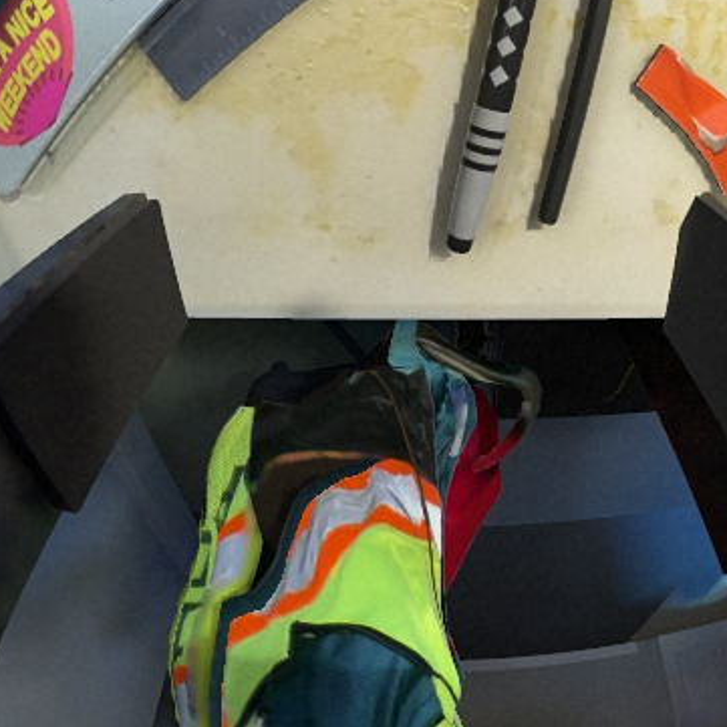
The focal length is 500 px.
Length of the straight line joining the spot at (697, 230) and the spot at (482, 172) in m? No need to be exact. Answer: approximately 0.10 m
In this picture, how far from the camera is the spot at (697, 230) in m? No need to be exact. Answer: approximately 0.06 m
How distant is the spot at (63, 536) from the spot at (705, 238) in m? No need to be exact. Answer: approximately 1.57 m
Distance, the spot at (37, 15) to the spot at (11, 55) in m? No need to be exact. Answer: approximately 0.02 m
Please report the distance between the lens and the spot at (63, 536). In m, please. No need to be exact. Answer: approximately 1.22 m
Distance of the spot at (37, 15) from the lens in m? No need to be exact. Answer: approximately 0.12 m
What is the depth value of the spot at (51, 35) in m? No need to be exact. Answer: approximately 0.12 m
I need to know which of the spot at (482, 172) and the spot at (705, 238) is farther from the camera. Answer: the spot at (482, 172)
